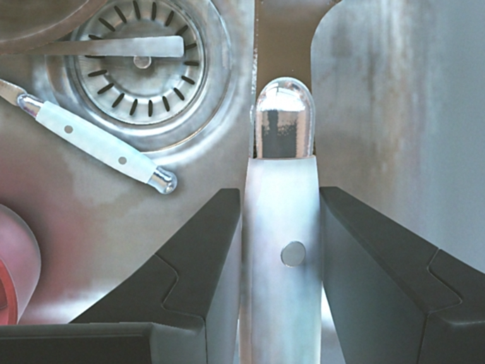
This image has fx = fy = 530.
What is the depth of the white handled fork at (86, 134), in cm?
32.6
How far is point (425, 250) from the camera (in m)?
0.077
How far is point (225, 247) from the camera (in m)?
0.079
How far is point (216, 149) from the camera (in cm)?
33.1
